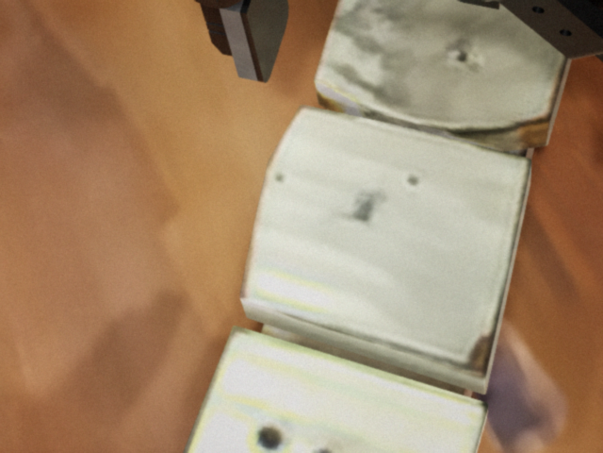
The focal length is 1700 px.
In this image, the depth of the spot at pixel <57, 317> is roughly 468 millimetres.
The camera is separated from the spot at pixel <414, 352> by 399 millimetres.
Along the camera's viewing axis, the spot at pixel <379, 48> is 434 millimetres out.
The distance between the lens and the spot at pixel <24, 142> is 492 millimetres.
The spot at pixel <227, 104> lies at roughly 492 millimetres from the camera.
